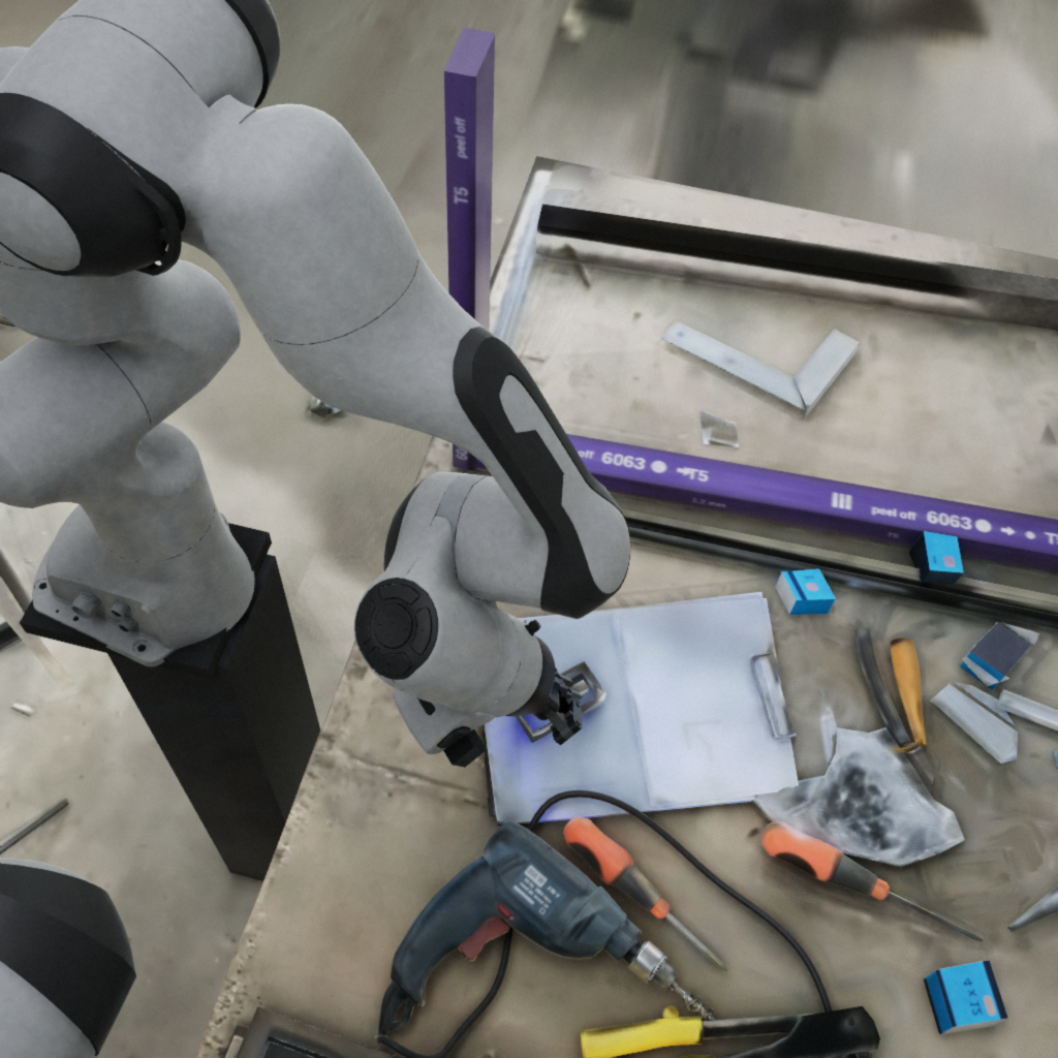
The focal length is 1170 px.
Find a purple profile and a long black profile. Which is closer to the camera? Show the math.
Purple profile: at (860, 518), depth ≈ 128.2 cm
Long black profile: at (964, 293), depth ≈ 147.3 cm
Depths: 128.2 < 147.3
Answer: purple profile
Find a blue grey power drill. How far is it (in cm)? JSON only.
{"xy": [558, 891], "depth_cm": 101.7}
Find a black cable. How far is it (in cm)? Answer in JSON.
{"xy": [580, 794], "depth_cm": 109.5}
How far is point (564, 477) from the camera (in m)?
0.800
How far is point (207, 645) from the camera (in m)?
1.180
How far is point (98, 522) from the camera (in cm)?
102.7
